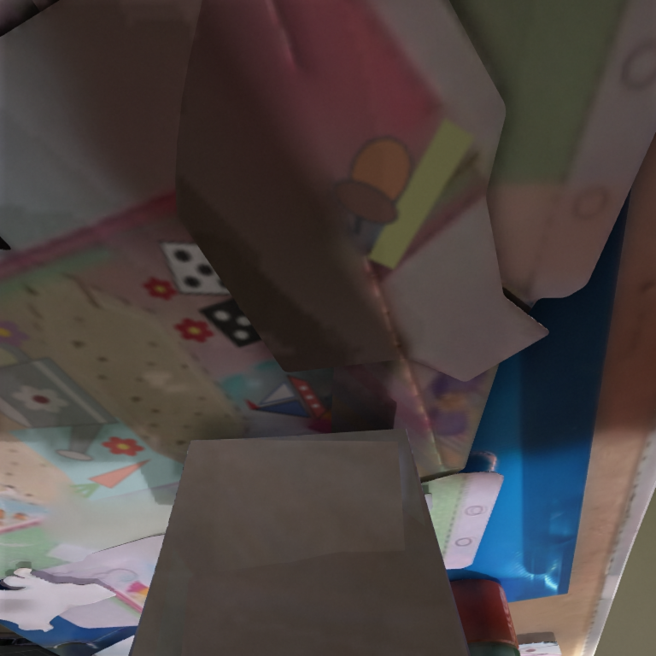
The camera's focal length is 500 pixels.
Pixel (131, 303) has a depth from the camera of 9 centimetres.
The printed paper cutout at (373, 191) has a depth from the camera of 7 centimetres.
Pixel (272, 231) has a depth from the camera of 8 centimetres.
